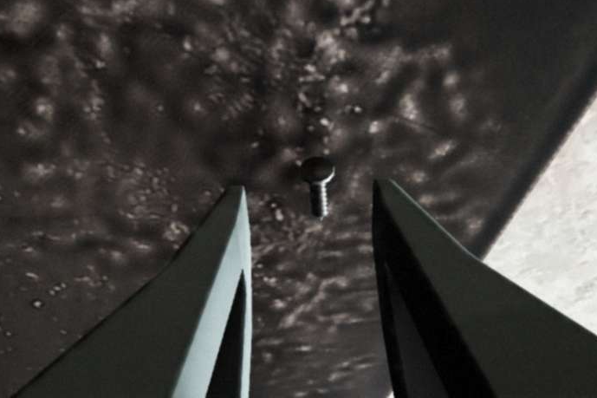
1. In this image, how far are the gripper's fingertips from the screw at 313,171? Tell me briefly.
The gap is 0.009 meters.
